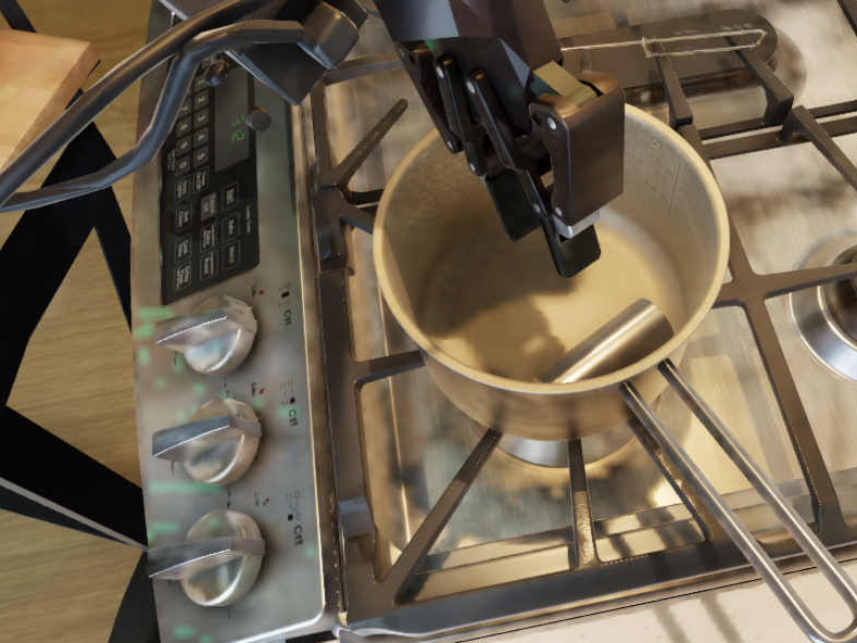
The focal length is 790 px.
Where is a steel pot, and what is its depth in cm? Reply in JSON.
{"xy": [660, 240], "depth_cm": 47.7}
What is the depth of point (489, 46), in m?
0.29
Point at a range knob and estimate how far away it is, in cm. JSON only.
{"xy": [208, 348], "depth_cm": 49.8}
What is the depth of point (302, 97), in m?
0.20
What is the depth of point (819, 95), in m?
0.65
